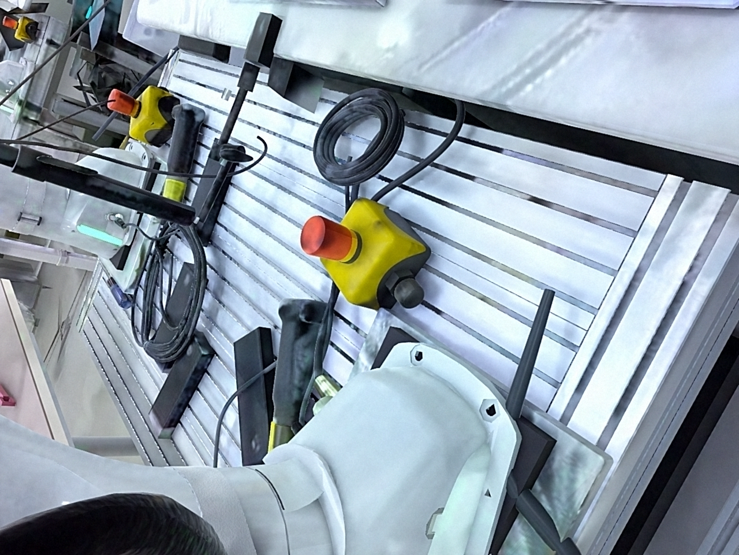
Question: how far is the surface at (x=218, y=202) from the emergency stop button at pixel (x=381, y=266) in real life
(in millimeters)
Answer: 412 mm

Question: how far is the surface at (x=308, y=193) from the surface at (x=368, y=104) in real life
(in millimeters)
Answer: 139 mm

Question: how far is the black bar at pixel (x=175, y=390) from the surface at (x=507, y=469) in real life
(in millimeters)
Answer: 537 mm

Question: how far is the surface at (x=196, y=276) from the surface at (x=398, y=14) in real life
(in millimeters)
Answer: 435 mm

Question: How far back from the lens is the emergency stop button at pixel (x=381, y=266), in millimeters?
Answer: 494 mm

